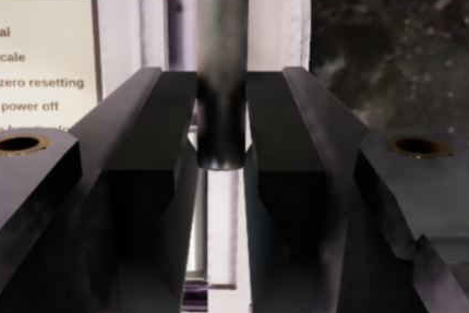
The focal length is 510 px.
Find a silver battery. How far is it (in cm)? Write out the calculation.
Location: (227, 21)
Edges: (196, 61), (247, 61)
Span in pixels = 247 - 196 = 51 px
Physical span: about 1.0 cm
Distance = focal length * physical span / span in pixels = 510 * 1.0 / 51 = 10.0 cm
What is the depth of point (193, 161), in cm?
10.6
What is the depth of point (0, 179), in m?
0.042
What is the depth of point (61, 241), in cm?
4.8
